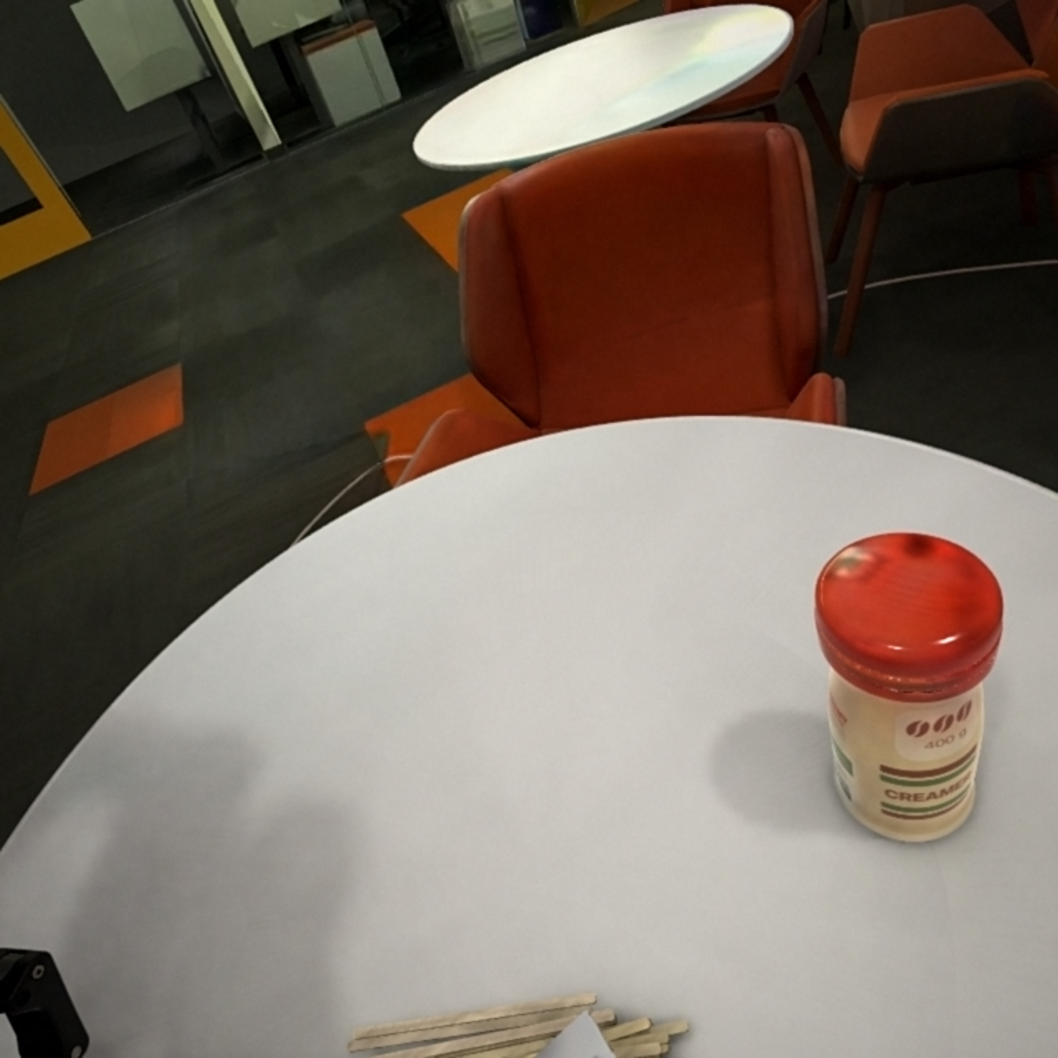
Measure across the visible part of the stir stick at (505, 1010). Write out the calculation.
True size ≈ 14.1 cm
Edge pixels: (352, 1034), (596, 997)
Apparent size = sqrt((596 - 352)^2 + (1034 - 997)^2) = 247 px
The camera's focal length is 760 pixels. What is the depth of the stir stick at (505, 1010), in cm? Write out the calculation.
Distance from the camera = focal length * true size / apparent size = 760 * 14.1 / 247 = 43.4 cm
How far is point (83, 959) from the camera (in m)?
0.516
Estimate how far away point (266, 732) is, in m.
0.615
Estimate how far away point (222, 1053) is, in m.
0.444
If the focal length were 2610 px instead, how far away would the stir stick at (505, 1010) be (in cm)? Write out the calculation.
Distance from the camera = focal length * true size / apparent size = 2610 * 14.1 / 247 = 149.0 cm
